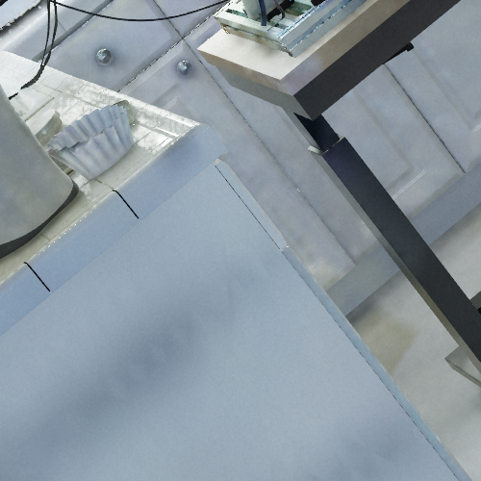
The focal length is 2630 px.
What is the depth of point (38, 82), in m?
4.675
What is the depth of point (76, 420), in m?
3.621
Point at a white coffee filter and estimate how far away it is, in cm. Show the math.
Location: (88, 146)
Opposite edges: (62, 163), (128, 121)
Span in pixels = √((128 − 62)² + (163 − 121)²) = 78 px
Real span ≈ 11.1 cm
Depth = focal length × real span / span in pixels = 2630 × 11.1 / 78 = 374.3 cm
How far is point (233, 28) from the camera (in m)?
4.423
